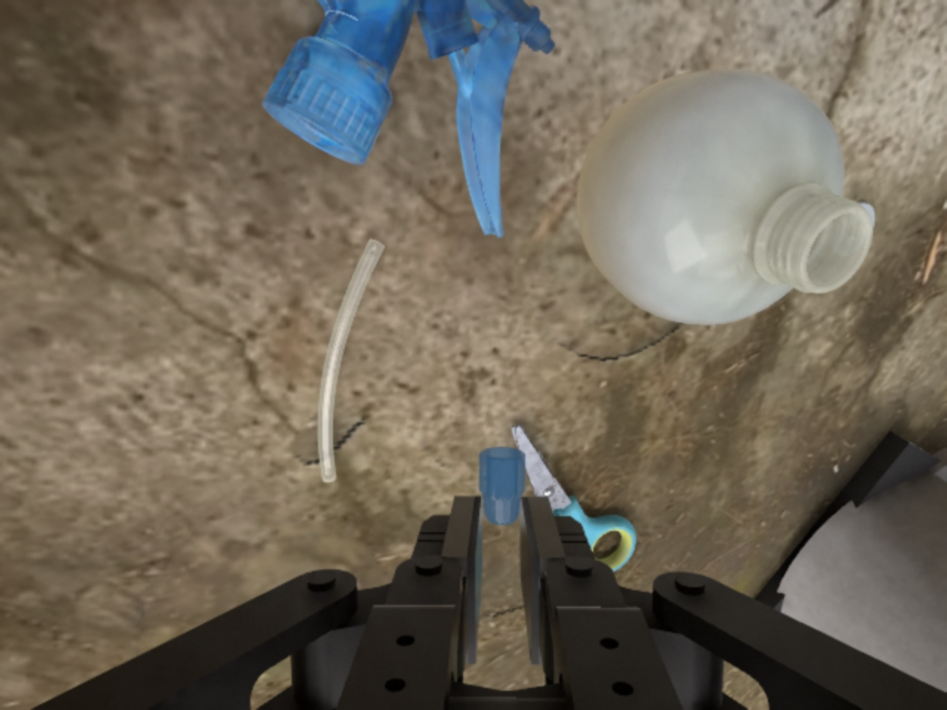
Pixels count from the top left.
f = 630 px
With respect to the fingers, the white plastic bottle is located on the right.
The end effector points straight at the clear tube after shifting 49 mm to the left and 54 mm up.
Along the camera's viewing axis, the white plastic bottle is 173 mm out.
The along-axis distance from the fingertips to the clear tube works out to 64 mm.
